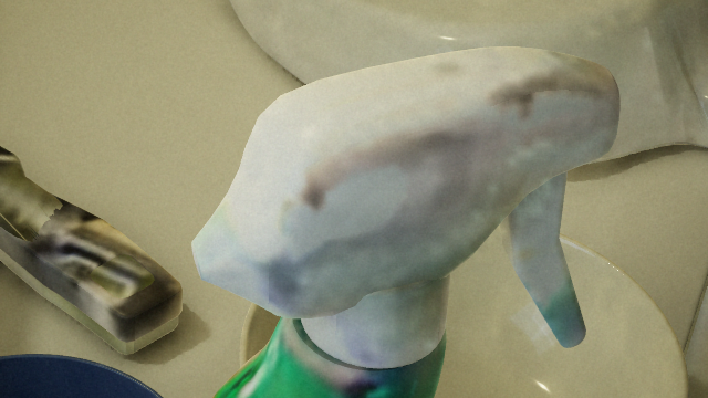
Input: Tell which is farther away: the spot at x=456, y=198 or the spot at x=159, y=115.
Output: The spot at x=159, y=115.
Input: Estimate how far from the lens the spot at x=297, y=17 is. Measure in cm.
Output: 86.0 centimeters.
Input: How far is the spot at x=159, y=115 located from the spot at x=696, y=209? Measure in cm.
Output: 21.6 centimeters.
Input: How far is the spot at x=696, y=209 from me, looking through this camera? Measure in cm.
Output: 81.4 centimeters.
Input: I'd like the distance from the camera to the spot at x=695, y=313. Measure in cm.
Output: 77.1 centimeters.
Input: Compute the depth of the spot at x=17, y=77 in camera coordinates. Measure in cm.
Output: 85.0 centimeters.
Input: Give me the range from the camera to the spot at x=51, y=207. Measure in cm.
Output: 76.0 centimeters.
Input: How far apart, point to point, are the spot at x=51, y=207 and the spot at x=297, y=17? Measure in cm.
Output: 15.4 centimeters.
